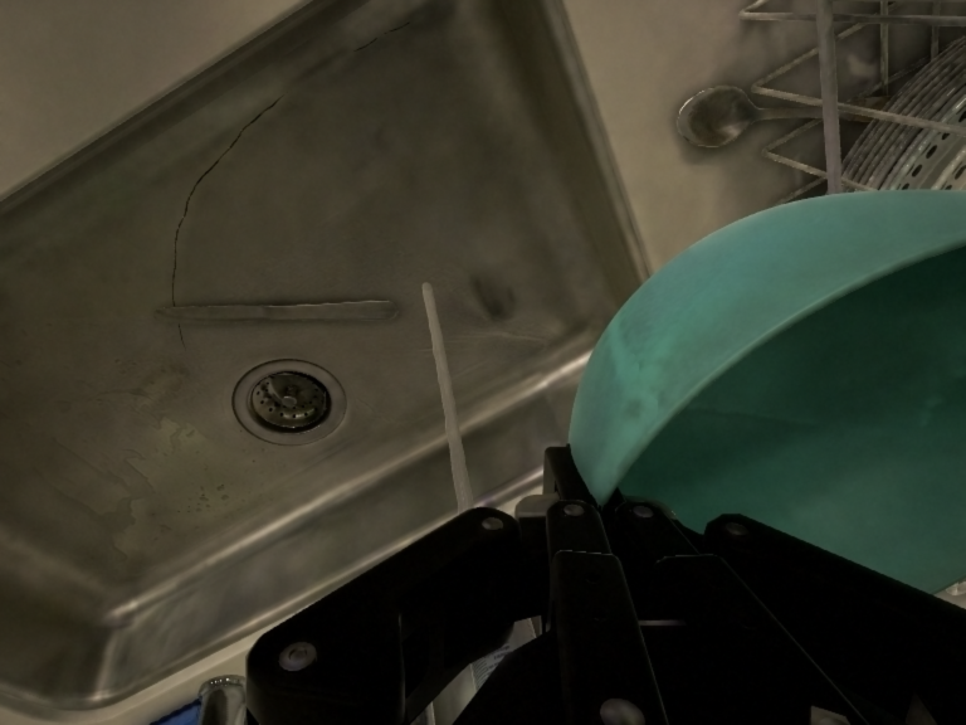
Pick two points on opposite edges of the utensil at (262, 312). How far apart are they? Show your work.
Real size ≈ 22.0 cm
Opposite edges: (153, 315), (398, 309)
Size in pixels = √((398 − 153)² + (315 − 309)²) = 245 px
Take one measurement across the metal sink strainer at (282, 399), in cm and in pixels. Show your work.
Real size ≈ 7.9 cm
Opposite edges: (251, 399), (326, 399)
Size in pixels = 326 − 251 = 75 px
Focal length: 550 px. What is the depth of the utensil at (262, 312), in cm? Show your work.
Depth = focal length × real size / size in pixels = 550 × 22.0 / 245 = 49.4 cm
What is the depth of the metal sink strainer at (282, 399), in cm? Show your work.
Depth = focal length × real size / size in pixels = 550 × 7.9 / 75 = 57.9 cm
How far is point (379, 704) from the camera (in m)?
0.073
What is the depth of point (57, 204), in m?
0.422
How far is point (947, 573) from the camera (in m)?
0.201
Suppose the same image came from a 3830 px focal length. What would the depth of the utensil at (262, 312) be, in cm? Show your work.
Depth = focal length × real size / size in pixels = 3830 × 22.0 / 245 = 343.9 cm
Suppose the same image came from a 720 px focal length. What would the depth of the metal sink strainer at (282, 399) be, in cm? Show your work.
Depth = focal length × real size / size in pixels = 720 × 7.9 / 75 = 75.8 cm
